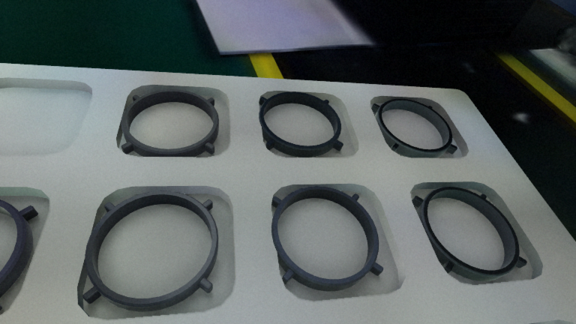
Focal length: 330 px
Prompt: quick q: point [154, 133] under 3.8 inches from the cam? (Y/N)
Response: N

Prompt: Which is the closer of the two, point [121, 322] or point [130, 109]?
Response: Point [121, 322] is nearer.

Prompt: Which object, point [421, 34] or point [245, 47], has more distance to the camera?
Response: Point [421, 34] is further away.

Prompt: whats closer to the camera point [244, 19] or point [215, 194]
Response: point [215, 194]

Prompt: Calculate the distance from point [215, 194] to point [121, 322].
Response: My estimate is 2.4 inches.

